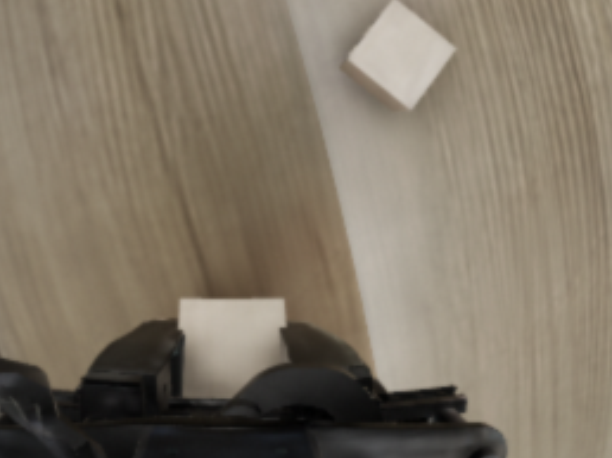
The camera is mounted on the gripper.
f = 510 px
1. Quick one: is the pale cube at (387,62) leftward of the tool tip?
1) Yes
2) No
2
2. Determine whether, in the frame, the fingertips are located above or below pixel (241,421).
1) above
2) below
1
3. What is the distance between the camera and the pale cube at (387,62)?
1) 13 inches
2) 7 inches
2
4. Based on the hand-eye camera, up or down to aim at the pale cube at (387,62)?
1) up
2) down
1
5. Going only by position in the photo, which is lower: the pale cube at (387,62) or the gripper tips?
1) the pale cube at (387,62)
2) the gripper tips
2
